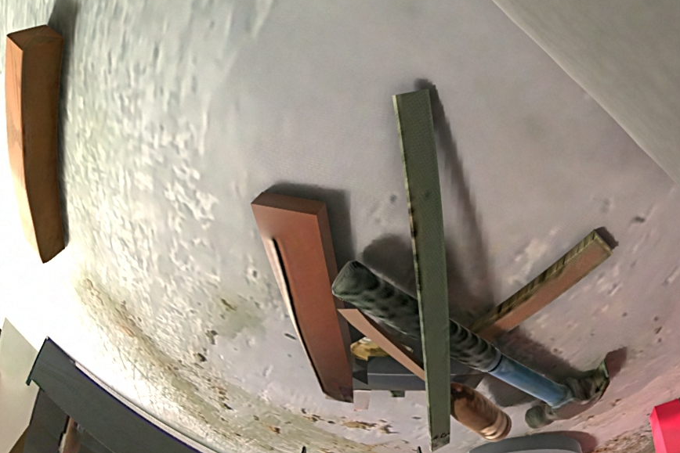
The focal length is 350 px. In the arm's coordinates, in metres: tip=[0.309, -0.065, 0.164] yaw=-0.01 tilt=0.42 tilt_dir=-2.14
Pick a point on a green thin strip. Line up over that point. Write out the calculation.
Green thin strip: pixel (412, 131)
Spot straight below the gripper: (412, 240)
Gap right in the picture ≈ -0.004 m
Gap up in the picture ≈ 0.078 m
Picture right, in the arm's axes = (cos(yaw), sin(yaw)) = (cos(-0.01), sin(-0.01)) = (1.000, -0.010)
Picture up, in the arm's axes = (-sin(yaw), cos(yaw)) = (0.010, 1.000)
Move = gap right · picture right + gap up · picture up = -0.004 · (1.000, -0.010) + 0.078 · (0.010, 1.000) = (-0.003, 0.078) m
Target = tip + move = (0.309, -0.065) + (-0.003, 0.078) = (0.306, 0.013) m
Distance to move = √((-0.003)² + 0.078²) = 0.078 m
Lined up before moving (within 0.02 m)? 0.078 ≥ 0.02, so no
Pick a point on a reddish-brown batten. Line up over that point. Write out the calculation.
Reddish-brown batten: pixel (310, 310)
Spot straight below the gripper: (412, 240)
Gap right in the picture ≈ -0.070 m
Gap up in the picture ≈ -0.065 m
Picture right, in the arm's axes = (cos(yaw), sin(yaw)) = (cos(-0.01), sin(-0.01)) = (1.000, -0.010)
Picture up, in the arm's axes = (-sin(yaw), cos(yaw)) = (0.010, 1.000)
Move = gap right · picture right + gap up · picture up = -0.070 · (1.000, -0.010) + (-0.065) · (0.010, 1.000) = (-0.071, -0.064) m
Target = tip + move = (0.309, -0.065) + (-0.071, -0.064) = (0.238, -0.129) m
Distance to move = √((-0.071)² + (-0.064)²) = 0.096 m
Lined up before moving (within 0.02 m)? 0.096 ≥ 0.02, so no
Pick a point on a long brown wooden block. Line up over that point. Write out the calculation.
Long brown wooden block: pixel (39, 102)
Spot straight below the gripper: (412, 240)
Gap right in the picture ≈ -0.339 m
Gap up in the picture ≈ 0.109 m
Picture right, in the arm's axes = (cos(yaw), sin(yaw)) = (cos(-0.01), sin(-0.01)) = (1.000, -0.010)
Picture up, in the arm's axes = (-sin(yaw), cos(yaw)) = (0.010, 1.000)
Move = gap right · picture right + gap up · picture up = -0.339 · (1.000, -0.010) + 0.109 · (0.010, 1.000) = (-0.338, 0.112) m
Target = tip + move = (0.309, -0.065) + (-0.338, 0.112) = (-0.029, 0.047) m
Distance to move = √((-0.338)² + 0.112²) = 0.356 m
Lined up before moving (within 0.02 m)? 0.356 ≥ 0.02, so no
